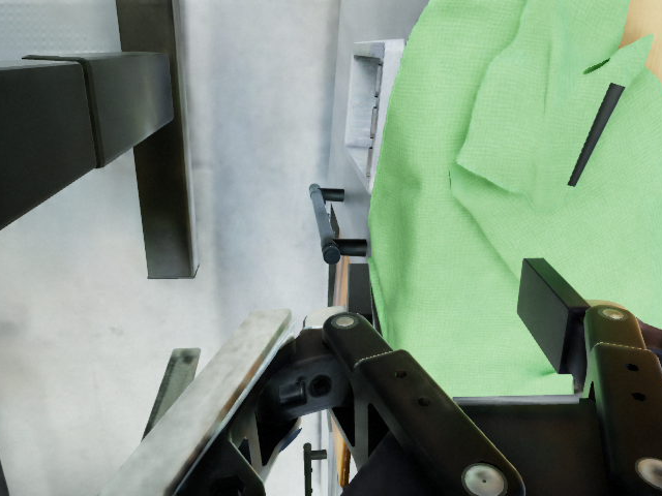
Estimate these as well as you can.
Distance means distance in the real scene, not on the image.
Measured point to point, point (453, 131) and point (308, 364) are 14.5 centimeters apart.
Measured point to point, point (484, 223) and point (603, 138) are 6.7 centimeters apart.
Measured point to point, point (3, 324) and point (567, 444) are 98.2 centimeters apart.
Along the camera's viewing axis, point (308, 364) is 11.5 centimeters out.
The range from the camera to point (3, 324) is 85.5 centimeters.
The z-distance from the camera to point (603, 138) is 22.2 centimeters.
